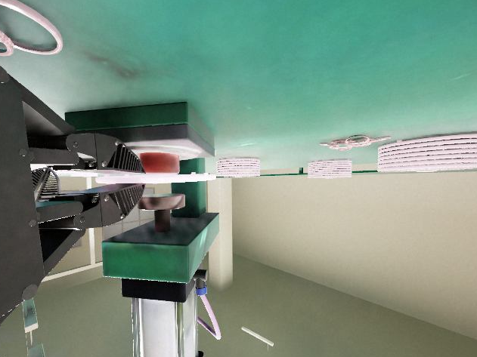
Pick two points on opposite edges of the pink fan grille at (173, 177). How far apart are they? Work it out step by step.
Real span ≈ 12.4 cm
Endpoints: (96, 179), (216, 176)
Span in pixels = √((216 - 96)² + (179 - 176)²) = 120 px
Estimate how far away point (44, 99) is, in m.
0.155
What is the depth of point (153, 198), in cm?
21.3
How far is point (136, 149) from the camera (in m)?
0.187
